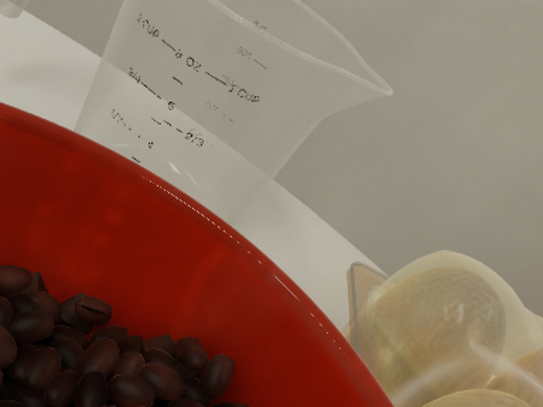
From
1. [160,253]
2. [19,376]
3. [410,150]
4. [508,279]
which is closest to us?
[19,376]

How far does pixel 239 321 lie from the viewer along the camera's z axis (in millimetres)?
146

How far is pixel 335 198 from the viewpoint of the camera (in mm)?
602

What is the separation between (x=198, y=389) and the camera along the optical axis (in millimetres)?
141

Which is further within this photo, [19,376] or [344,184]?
[344,184]

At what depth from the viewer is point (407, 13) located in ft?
1.703

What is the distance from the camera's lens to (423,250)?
2.089ft

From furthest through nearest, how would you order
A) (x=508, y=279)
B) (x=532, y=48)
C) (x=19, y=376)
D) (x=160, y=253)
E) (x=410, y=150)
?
(x=508, y=279) → (x=410, y=150) → (x=532, y=48) → (x=160, y=253) → (x=19, y=376)

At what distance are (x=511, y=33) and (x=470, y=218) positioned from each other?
0.574 ft

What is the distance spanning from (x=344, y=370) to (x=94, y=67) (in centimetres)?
23.7

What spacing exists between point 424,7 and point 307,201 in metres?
0.194

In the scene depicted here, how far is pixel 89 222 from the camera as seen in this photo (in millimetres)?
148

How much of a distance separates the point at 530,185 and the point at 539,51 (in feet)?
0.418

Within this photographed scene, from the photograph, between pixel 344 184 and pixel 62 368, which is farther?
pixel 344 184

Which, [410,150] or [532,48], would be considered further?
[410,150]

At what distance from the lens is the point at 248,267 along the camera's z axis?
0.479 feet

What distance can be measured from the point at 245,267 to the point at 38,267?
4.6 centimetres

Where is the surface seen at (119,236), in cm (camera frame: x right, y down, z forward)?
(-3.4, 0.7, 14.9)

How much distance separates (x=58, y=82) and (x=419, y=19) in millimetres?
326

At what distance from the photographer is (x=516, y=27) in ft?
1.738

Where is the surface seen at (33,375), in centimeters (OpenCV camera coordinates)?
(-4.7, 3.4, 13.0)

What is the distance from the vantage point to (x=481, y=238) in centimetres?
63.3

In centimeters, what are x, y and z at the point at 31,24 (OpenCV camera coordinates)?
(-11.7, -8.7, 32.2)
